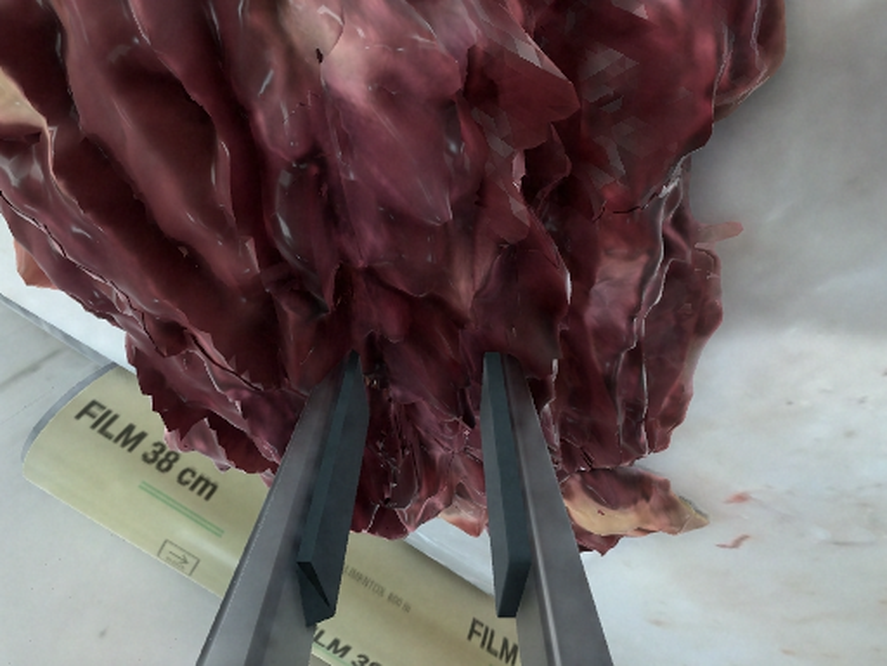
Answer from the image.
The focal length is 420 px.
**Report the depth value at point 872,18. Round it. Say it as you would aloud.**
eight centimetres

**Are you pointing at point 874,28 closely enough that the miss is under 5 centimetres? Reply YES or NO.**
NO

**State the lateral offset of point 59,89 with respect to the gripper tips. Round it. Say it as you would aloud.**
six centimetres left

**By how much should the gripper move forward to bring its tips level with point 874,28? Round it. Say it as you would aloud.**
three centimetres

